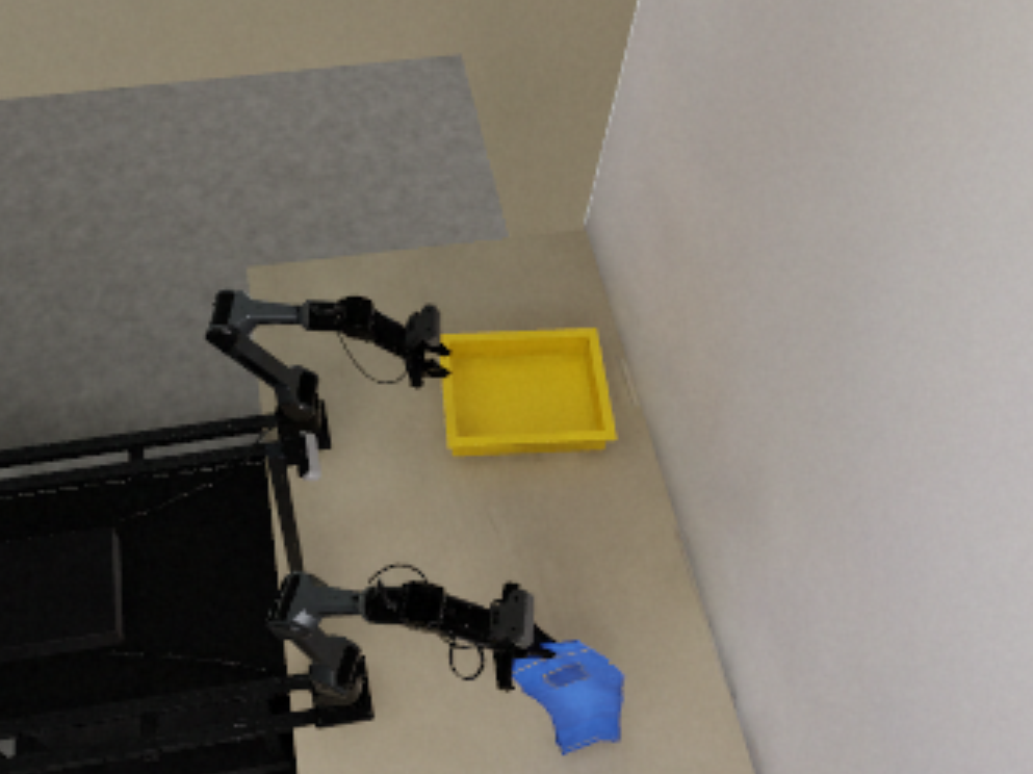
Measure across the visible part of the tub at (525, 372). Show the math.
Actual span ≈ 36.3 cm
Edges: (443, 395), (608, 388)
Span in the image = √((608 − 443)² + (395 − 388)²) = 165 px
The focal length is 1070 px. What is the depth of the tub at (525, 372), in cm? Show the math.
Depth = focal length × actual span ÷ span in the image = 1070 × 36.3 ÷ 165 = 235.4 cm
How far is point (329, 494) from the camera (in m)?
2.29
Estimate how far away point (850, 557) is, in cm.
157.5
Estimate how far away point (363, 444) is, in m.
2.36
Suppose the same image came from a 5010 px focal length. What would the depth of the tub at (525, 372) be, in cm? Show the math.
Depth = focal length × actual span ÷ span in the image = 5010 × 36.3 ÷ 165 = 1102.2 cm
